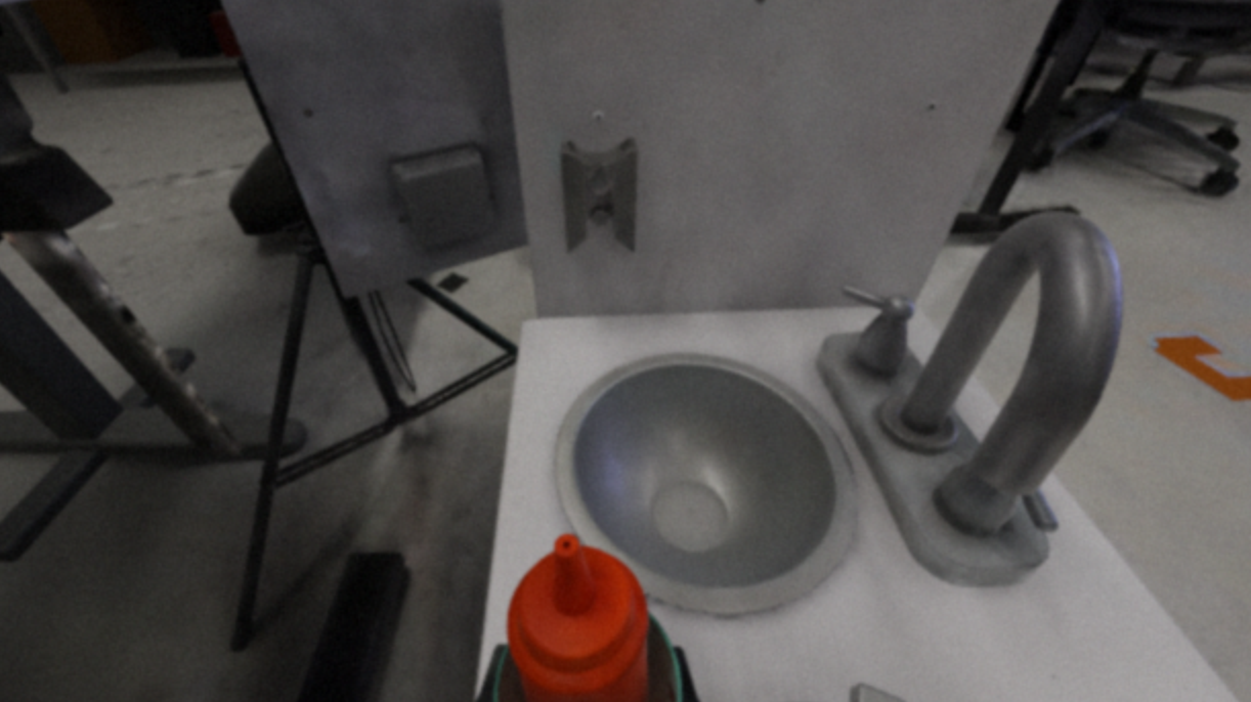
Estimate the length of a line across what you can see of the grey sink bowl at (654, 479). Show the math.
True size: about 16.1 cm
Opposite edges: (588, 386), (827, 577)
Apparent size = sqrt((827 - 588)^2 + (577 - 386)^2) = 306 px
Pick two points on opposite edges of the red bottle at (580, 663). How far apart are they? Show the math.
True size: about 3.2 cm
Opposite edges: (516, 664), (646, 662)
Apparent size = sqrt((646 - 516)^2 + (664 - 662)^2) = 130 px
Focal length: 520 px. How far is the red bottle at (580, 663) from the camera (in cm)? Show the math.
Distance = focal length * true size / apparent size = 520 * 3.2 / 130 = 12.8 cm
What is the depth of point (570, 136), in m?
0.308
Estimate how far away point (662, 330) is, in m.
0.383
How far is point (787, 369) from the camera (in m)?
0.349
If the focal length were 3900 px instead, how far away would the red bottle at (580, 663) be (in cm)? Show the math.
Distance = focal length * true size / apparent size = 3900 * 3.2 / 130 = 96.0 cm
